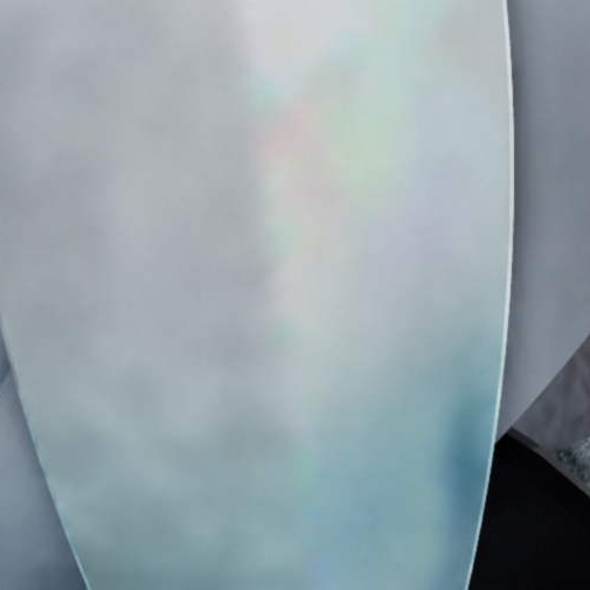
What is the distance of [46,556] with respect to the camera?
67 millimetres

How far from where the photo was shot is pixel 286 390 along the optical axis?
5.7 cm

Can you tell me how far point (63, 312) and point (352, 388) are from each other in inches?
1.22

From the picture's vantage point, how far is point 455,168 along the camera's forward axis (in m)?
0.05

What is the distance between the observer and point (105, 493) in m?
0.06

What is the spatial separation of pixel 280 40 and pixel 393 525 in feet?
0.18

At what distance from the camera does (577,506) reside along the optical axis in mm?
81

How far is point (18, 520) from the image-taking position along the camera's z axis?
6.5 centimetres

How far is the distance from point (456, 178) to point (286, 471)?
36 millimetres

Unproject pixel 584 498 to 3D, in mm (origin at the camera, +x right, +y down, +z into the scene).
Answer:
(50, 34, 81)

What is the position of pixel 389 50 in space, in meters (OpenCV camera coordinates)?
(0.009, -0.023, 0.047)

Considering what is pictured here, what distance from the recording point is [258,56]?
1.83 inches

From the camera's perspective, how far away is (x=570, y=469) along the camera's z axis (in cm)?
21.0

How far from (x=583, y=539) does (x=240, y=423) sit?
6.9 cm
